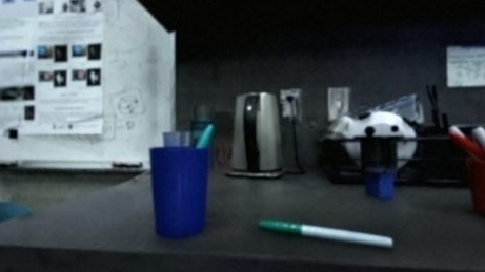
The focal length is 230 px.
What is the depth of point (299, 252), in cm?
23.4
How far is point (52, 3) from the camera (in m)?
1.065
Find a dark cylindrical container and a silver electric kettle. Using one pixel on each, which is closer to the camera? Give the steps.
Dark cylindrical container: pixel (379, 161), depth ~ 41.6 cm
Silver electric kettle: pixel (263, 136), depth ~ 64.2 cm
Depths: 41.6 < 64.2
Closer to the camera: dark cylindrical container
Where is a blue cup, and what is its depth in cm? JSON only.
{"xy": [188, 173], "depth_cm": 26.7}
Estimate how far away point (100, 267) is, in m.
0.242
